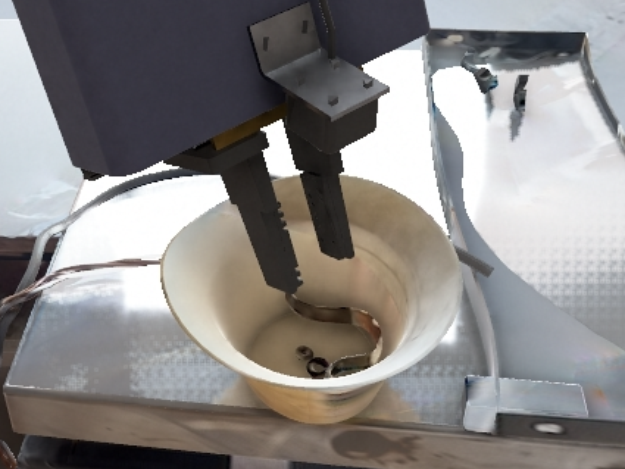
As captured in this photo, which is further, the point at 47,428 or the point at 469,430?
the point at 47,428

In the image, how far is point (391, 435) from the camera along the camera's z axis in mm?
478

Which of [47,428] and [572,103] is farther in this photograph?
[572,103]

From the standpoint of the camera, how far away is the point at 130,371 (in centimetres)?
49.5

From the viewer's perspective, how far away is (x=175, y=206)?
0.61 meters

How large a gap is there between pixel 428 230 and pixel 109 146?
23.8cm

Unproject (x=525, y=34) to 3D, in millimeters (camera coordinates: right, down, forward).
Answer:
(183, -173, 769)

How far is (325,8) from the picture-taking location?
11.98 inches

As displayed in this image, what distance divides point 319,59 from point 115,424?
273mm

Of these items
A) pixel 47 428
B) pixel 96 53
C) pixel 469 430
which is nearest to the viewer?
pixel 96 53

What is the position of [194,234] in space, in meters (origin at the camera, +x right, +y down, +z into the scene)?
(-0.064, 0.000, 0.471)

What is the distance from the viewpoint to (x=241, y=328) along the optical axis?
1.631ft

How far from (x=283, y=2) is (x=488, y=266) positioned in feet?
0.88

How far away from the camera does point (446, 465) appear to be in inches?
19.32

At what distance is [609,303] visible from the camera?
1.798 feet

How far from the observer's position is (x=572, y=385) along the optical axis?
48.7cm

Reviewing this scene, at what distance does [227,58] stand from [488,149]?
0.41 metres

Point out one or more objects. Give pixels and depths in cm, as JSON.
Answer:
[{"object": "thin wavy strip", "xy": [352, 363], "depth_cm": 48.4}]
